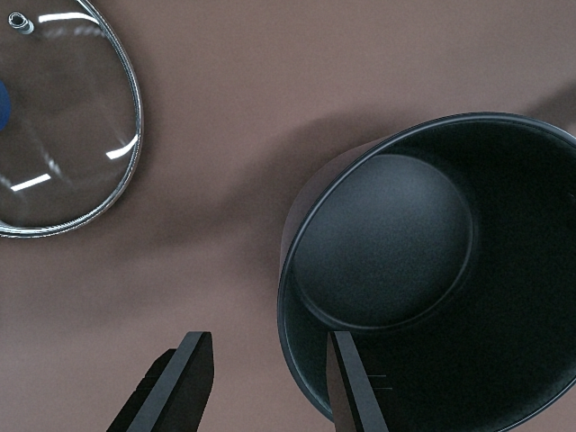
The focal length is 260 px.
How far is the surface at (520, 58) located from the surface at (110, 317) in cm? Answer: 36.4 cm
How far away does the surface at (77, 297) sit from the point where this was shot in cm? Answer: 20.0 cm
Measure how far the surface at (77, 297) and the surface at (394, 237) are from each other. In cm, please. Answer: 25.2 cm
distance from the surface at (124, 34) to the surface at (93, 250) in cm? Answer: 15.1 cm
